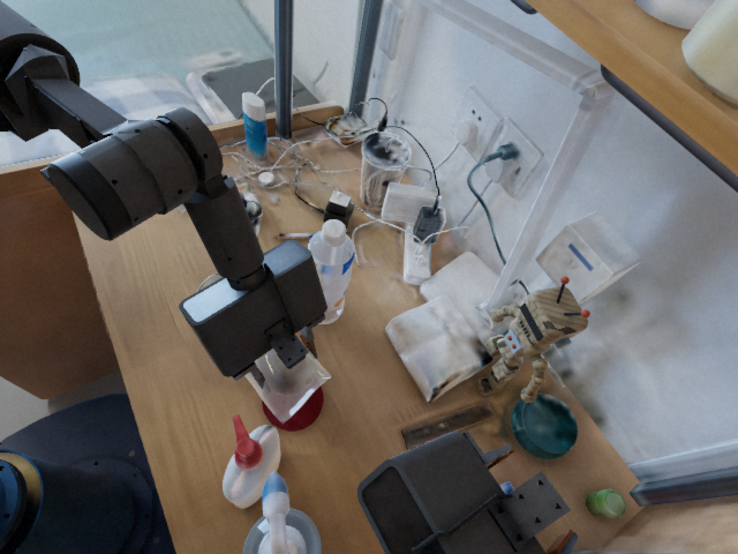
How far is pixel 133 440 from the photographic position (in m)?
0.95

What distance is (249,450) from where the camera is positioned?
36.8 cm

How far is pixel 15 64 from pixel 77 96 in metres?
0.05

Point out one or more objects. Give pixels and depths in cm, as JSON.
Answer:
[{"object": "dark flat bar", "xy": [473, 416], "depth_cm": 60.8}]

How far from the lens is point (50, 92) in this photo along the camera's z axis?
1.027 ft

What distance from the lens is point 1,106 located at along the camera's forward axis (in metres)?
0.34

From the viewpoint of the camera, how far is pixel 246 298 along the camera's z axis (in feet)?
1.34

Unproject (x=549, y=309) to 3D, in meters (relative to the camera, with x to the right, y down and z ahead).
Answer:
(0.202, 0.037, 0.472)

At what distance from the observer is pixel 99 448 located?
0.93m

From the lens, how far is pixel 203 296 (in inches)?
16.44

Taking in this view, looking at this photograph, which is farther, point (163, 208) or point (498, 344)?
point (498, 344)

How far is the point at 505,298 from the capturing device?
0.66 m

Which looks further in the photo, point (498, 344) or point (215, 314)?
point (498, 344)

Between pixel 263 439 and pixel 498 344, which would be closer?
pixel 263 439

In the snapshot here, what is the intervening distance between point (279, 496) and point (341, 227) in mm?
289

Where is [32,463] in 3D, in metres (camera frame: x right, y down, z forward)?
(-0.467, 0.259, 0.587)

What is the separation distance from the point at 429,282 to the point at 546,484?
43.9cm
